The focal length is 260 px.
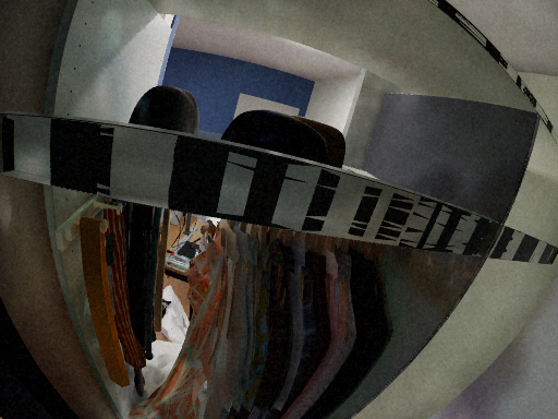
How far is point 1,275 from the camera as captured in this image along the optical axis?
17.6cm

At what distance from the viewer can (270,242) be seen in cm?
51.5

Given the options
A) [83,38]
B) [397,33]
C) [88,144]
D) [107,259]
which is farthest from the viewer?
[107,259]

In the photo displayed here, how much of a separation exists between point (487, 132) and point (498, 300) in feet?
2.76

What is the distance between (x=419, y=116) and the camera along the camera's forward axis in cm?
57.9

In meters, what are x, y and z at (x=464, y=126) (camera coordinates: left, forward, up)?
(-0.404, 0.431, 0.181)

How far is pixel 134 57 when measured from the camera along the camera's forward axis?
1.308 feet

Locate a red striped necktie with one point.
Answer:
(119, 287)

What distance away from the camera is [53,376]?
26.7 cm

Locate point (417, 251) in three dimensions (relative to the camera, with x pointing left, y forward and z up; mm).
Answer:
(-324, 530, -98)

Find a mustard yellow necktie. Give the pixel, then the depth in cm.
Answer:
(96, 299), 34.7 cm

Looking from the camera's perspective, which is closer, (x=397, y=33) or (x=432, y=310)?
(x=397, y=33)

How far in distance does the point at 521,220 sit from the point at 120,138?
1.27 m

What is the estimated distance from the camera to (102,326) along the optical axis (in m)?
0.38

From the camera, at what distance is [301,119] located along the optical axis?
0.55 m

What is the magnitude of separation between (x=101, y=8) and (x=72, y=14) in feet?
0.23

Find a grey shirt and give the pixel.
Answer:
(242, 388)

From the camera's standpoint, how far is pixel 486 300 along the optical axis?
31.95 inches

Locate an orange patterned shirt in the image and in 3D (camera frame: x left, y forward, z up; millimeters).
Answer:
(216, 284), at (102, 394, -121)

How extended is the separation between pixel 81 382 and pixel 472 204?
947 mm
